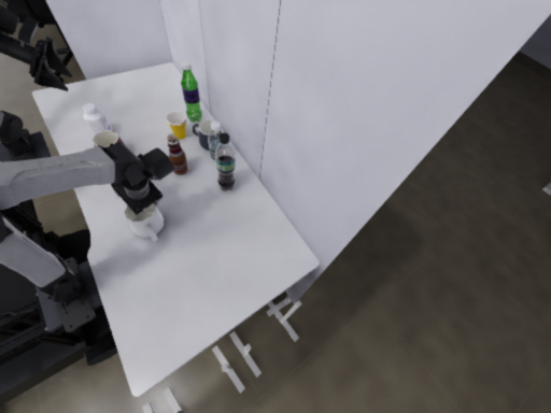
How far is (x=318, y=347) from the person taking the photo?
55.23 inches

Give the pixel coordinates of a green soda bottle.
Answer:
(186, 89)

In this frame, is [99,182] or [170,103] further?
[170,103]

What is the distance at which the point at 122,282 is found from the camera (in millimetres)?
749

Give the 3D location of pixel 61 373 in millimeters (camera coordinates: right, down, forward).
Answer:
(-981, 768, 1216)

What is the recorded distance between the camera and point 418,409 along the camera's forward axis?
1314mm

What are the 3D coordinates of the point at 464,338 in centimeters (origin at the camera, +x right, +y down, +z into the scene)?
(108.5, 75.8, 152.3)

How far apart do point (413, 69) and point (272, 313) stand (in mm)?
1358

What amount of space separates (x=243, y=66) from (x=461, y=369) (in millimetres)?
1817

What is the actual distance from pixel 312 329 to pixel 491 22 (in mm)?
1457

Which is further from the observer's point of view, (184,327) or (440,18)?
(184,327)

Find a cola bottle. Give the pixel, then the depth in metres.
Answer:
(223, 162), 0.812 metres

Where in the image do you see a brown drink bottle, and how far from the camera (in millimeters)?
(172, 140), 832 millimeters

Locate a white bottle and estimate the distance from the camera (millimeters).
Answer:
(98, 120), 935 millimeters

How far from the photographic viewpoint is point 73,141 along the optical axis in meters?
0.98

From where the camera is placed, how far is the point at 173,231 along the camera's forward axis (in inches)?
33.36

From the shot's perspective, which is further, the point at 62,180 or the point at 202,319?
the point at 202,319

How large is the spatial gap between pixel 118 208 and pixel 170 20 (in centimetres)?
80.3

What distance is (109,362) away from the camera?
4.130 ft

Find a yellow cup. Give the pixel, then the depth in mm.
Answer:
(180,118), 1030 mm

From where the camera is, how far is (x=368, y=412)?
1.28 meters

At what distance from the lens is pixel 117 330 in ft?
2.25
